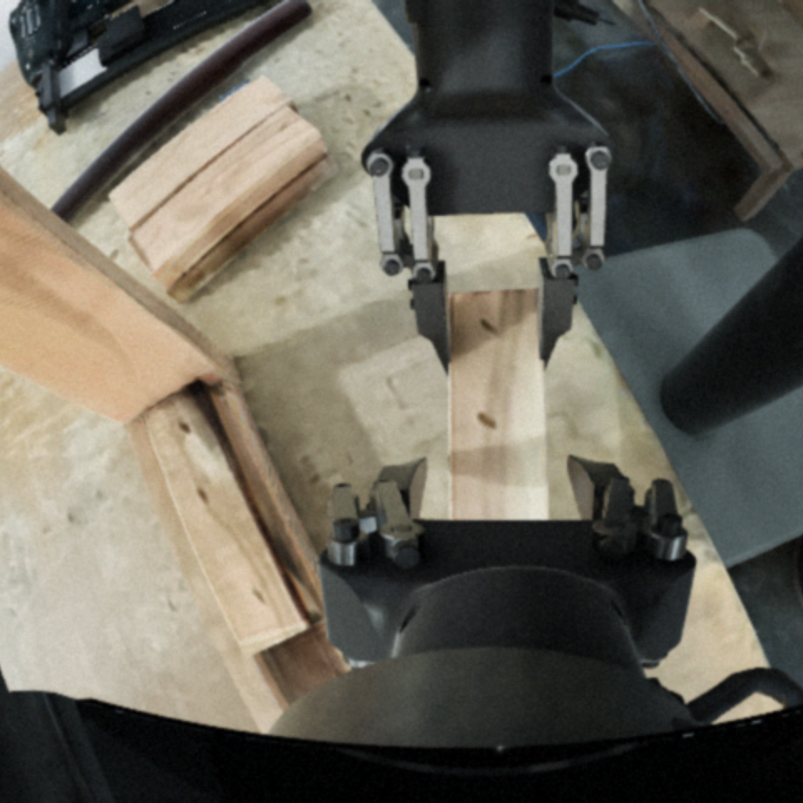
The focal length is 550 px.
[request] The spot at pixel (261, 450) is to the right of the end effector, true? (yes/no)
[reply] no
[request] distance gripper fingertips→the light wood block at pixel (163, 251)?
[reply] Close to 272 mm.
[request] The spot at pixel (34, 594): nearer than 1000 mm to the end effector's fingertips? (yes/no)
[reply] yes
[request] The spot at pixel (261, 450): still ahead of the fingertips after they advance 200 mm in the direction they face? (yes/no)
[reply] no
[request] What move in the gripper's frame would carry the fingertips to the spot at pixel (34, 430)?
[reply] The gripper should go 370 mm to the left, 20 mm down and 98 mm forward.
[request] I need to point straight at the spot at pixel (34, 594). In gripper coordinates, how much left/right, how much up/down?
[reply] To line the gripper up with the spot at pixel (34, 594) in its own frame, it should move 354 mm to the left and 140 mm down.
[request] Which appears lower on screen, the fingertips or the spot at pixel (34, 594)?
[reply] In the 2D image, the spot at pixel (34, 594) appears lower than the fingertips.
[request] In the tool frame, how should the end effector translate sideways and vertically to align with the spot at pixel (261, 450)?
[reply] In the tool frame, pointing the fingers straight at the spot at pixel (261, 450) calls for a shift of 145 mm to the left and 22 mm down.
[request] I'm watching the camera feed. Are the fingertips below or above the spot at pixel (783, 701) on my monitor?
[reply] The fingertips appear above the spot at pixel (783, 701) in the photo.
